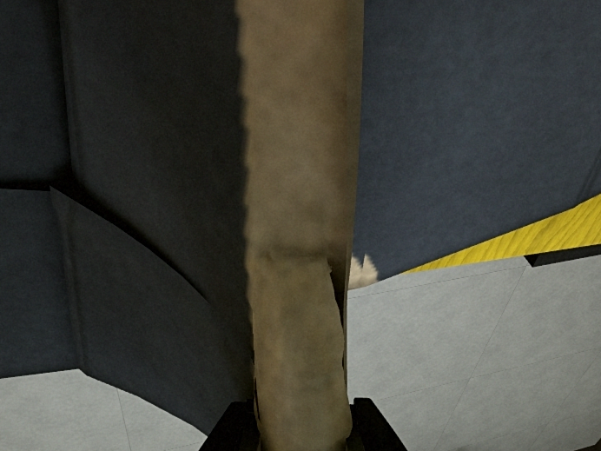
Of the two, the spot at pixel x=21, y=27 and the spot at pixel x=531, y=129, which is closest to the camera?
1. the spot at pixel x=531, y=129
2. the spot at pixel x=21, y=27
2
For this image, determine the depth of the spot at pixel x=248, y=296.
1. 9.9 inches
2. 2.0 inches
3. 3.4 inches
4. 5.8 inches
3
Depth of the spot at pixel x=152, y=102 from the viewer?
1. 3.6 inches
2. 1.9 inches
1
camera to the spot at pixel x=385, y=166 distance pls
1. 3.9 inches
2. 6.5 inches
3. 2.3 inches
2
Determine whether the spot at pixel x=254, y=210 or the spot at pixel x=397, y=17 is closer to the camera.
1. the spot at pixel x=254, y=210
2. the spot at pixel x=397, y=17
1
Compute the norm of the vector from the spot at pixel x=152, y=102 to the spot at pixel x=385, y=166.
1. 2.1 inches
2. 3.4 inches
2
